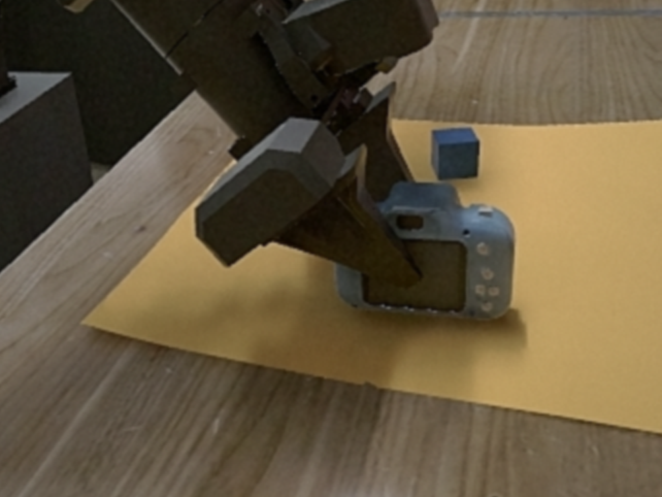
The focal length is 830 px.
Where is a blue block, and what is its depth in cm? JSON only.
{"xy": [464, 156], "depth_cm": 51.7}
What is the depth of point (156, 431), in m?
0.355
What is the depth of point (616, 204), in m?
0.477
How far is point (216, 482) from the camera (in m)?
0.326
